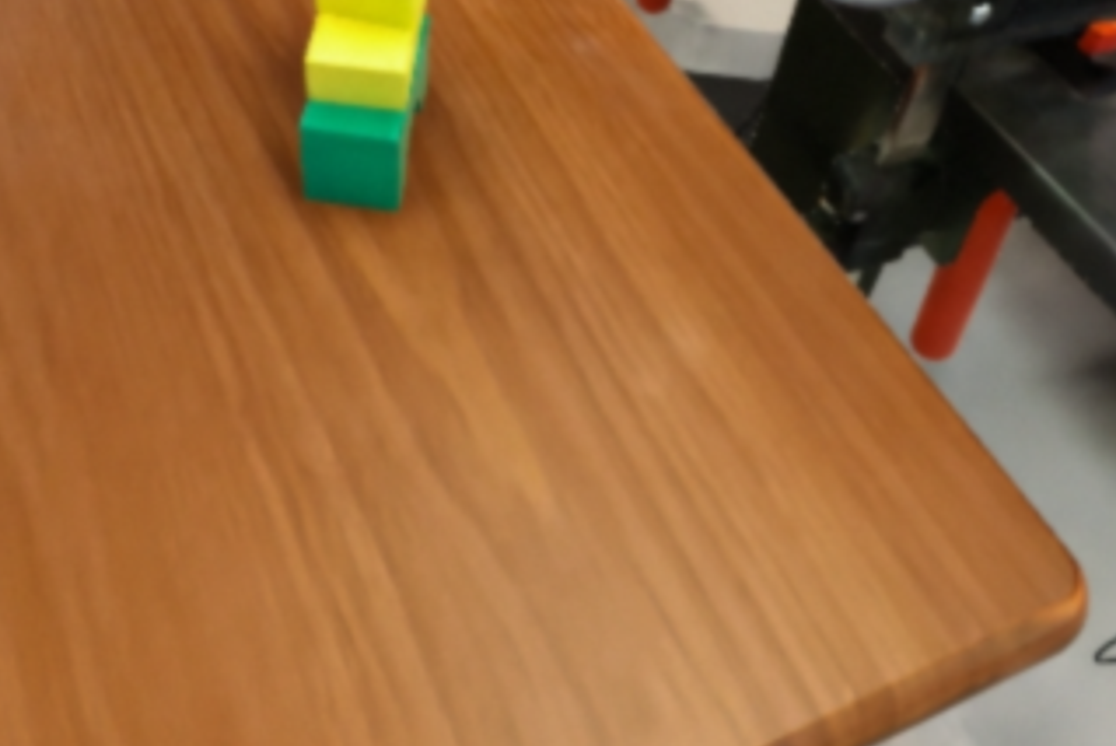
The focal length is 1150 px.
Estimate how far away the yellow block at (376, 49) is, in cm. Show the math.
Real size ≈ 3.1 cm
Edges: (307, 42), (415, 54)
Apparent size = √((415 - 307)² + (54 - 42)²) = 109 px
Distance from the camera = focal length · real size / apparent size = 1150 · 3.1 / 109 = 32.7 cm
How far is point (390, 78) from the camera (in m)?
0.33
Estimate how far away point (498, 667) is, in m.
0.27
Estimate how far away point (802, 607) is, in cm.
28.5
